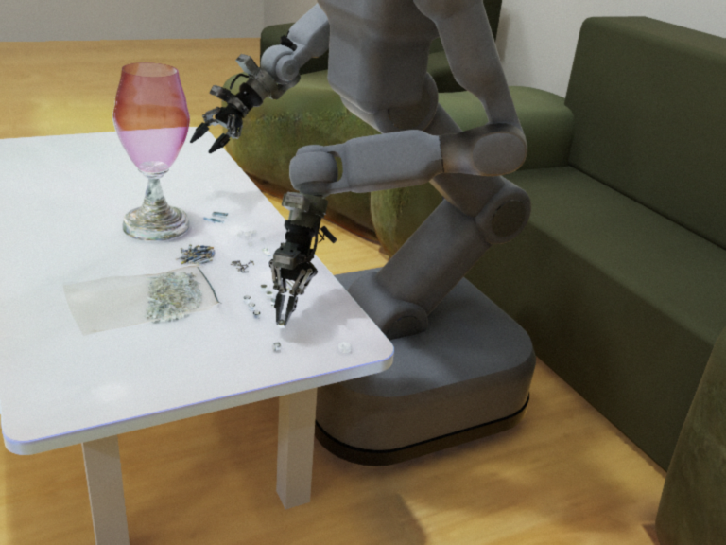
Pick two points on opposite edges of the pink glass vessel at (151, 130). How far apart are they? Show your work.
True span: about 40.7 cm
Edge pixels: (151, 62), (151, 241)
Apparent span = 241 - 62 = 179 px
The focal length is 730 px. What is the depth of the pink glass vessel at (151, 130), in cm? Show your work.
Depth = focal length * true span / apparent span = 730 * 40.7 / 179 = 166.0 cm
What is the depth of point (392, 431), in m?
1.67
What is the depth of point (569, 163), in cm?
251.4
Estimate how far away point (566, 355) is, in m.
2.07
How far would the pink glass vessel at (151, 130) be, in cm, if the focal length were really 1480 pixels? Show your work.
Depth = focal length * true span / apparent span = 1480 * 40.7 / 179 = 336.5 cm
